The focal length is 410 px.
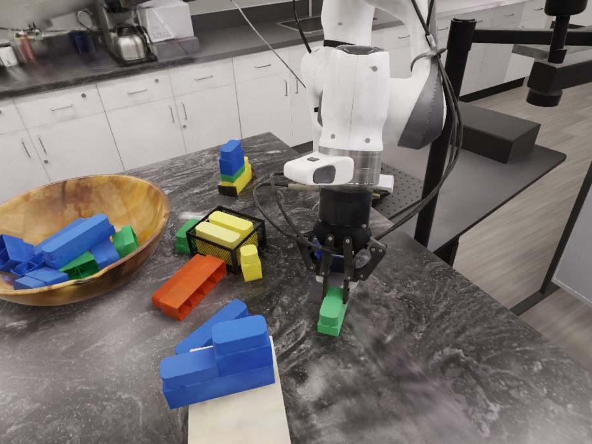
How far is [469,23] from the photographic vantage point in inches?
25.38

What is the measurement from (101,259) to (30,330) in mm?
155

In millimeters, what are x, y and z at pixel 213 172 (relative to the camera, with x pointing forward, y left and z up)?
(1046, 212, 127)

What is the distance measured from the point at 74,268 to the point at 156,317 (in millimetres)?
207

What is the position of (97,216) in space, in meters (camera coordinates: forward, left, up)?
(0.771, 0.378, 0.010)

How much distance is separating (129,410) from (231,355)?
20.6 centimetres

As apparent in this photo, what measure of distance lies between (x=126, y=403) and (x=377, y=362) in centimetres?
35.1

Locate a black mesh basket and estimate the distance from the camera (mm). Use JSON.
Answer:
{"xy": [235, 255], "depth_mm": 711}

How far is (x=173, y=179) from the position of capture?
1.024 metres

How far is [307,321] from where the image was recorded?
64.6 centimetres

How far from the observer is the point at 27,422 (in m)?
0.525

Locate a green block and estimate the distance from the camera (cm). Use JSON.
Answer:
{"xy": [332, 313], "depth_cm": 58.5}

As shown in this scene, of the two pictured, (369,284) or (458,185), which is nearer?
(369,284)

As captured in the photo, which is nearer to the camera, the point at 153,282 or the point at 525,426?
the point at 525,426

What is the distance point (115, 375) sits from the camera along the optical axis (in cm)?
57.8

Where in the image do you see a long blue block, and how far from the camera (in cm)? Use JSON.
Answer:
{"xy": [92, 235], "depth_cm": 75.0}

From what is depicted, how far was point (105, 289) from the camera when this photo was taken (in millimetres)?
671

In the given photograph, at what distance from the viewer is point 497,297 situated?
1.955 metres

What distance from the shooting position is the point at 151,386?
1.843 ft

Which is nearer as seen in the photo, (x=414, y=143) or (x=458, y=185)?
(x=414, y=143)
